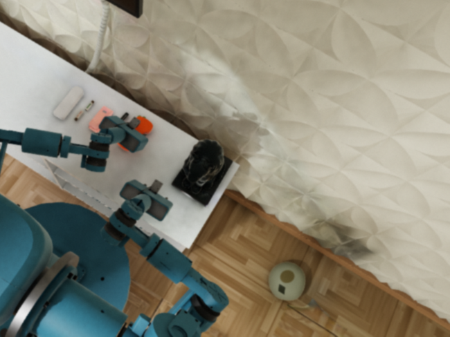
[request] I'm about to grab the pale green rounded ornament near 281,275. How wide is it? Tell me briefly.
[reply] About 0.15 meters across.
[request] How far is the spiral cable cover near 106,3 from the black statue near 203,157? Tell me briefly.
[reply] I'd say 0.51 meters.
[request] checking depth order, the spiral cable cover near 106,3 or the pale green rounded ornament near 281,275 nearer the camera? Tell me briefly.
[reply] Pretty sure it's the spiral cable cover.
